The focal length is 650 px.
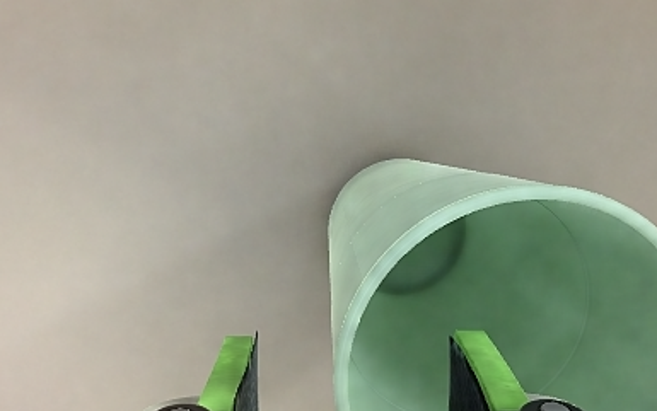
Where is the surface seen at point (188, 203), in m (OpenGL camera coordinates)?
(-0.063, 0.001, -0.292)

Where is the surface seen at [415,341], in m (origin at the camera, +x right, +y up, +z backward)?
(0.034, -0.054, -0.252)

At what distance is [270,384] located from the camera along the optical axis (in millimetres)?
311

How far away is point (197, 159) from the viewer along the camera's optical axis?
28.9cm

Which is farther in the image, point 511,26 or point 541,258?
point 511,26

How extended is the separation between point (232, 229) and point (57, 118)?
0.09 meters

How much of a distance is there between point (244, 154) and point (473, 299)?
11.7 cm

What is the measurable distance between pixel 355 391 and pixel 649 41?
22.2 cm

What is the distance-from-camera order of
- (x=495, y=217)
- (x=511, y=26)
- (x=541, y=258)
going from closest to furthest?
(x=541, y=258) < (x=495, y=217) < (x=511, y=26)

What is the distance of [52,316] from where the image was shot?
297mm

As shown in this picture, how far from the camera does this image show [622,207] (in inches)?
5.55

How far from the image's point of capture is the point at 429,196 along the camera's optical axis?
0.525ft

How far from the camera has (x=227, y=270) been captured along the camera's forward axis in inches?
11.79

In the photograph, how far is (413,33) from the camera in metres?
0.29

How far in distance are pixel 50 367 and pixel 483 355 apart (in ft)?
0.78

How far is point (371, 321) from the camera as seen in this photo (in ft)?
0.84

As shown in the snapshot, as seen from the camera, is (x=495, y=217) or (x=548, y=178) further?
(x=548, y=178)

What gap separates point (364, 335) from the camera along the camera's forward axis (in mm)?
234

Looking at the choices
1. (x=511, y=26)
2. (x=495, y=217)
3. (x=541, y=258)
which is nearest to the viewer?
(x=541, y=258)

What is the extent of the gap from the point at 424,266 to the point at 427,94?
3.10 inches

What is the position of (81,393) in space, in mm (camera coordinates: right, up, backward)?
(-118, -89, -304)

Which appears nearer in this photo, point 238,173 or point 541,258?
point 541,258
